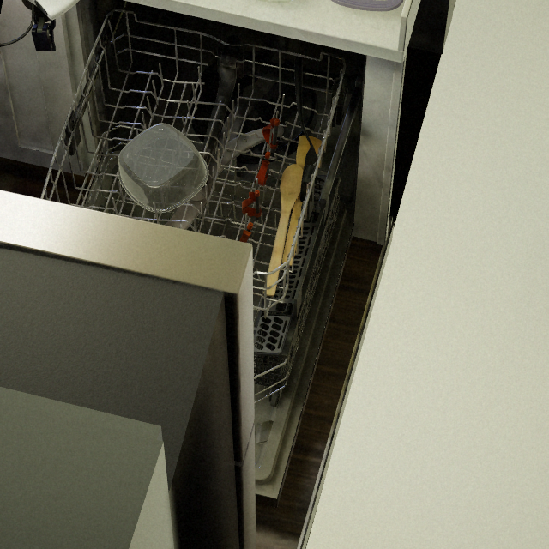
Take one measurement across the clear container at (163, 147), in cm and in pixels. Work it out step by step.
Real span ≈ 16.8 cm
Edge pixels: (134, 138), (187, 201)
Span in the image = √((187 - 134)² + (201 - 138)²) = 82 px
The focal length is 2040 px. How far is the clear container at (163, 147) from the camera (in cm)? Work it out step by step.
Distance = focal length · real span / span in the image = 2040 · 16.8 / 82 = 418.0 cm
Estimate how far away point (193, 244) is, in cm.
279.3
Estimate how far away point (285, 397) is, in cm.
434.1
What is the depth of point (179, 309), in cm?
274.9
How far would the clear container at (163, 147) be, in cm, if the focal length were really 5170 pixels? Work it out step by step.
Distance = focal length · real span / span in the image = 5170 · 16.8 / 82 = 1059.2 cm
